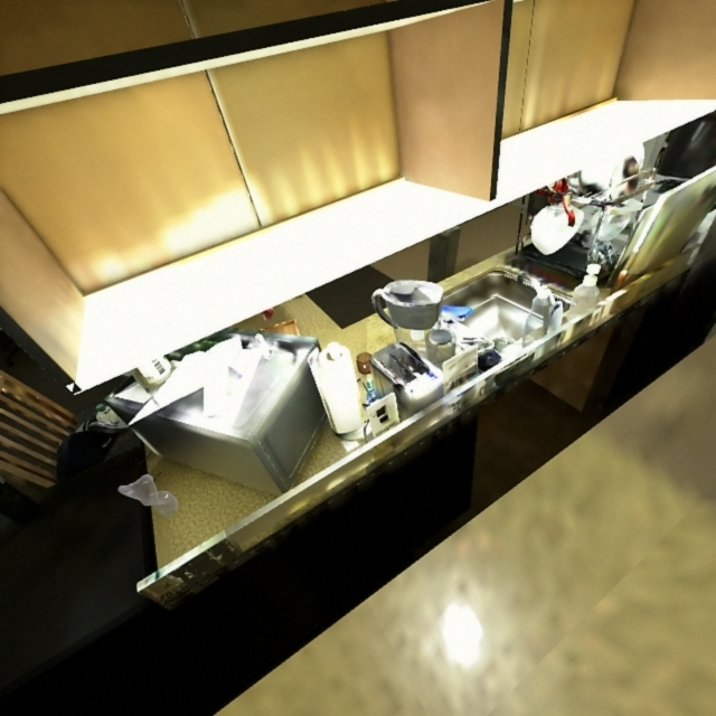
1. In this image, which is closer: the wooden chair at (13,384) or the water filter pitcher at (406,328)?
the water filter pitcher
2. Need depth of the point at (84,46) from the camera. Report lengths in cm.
52.4 cm
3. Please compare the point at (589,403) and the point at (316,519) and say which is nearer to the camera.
the point at (316,519)
